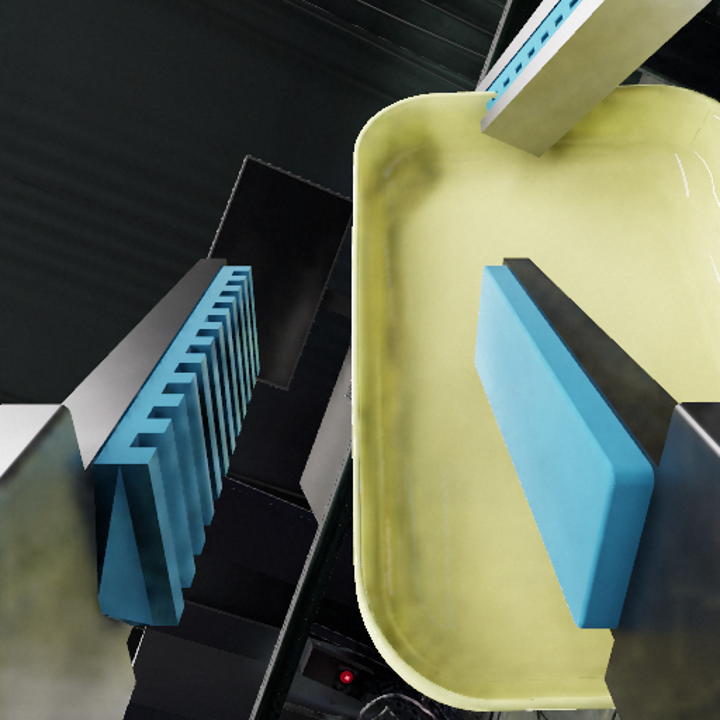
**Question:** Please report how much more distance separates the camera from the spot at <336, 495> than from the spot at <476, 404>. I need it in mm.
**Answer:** 943

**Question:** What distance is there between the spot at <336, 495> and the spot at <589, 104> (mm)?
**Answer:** 982

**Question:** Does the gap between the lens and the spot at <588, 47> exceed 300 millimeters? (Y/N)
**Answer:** N.

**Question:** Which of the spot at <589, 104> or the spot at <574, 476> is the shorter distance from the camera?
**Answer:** spot at <574, 476>

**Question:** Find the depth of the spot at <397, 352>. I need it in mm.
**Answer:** 127

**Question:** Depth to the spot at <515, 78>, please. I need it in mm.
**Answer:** 130

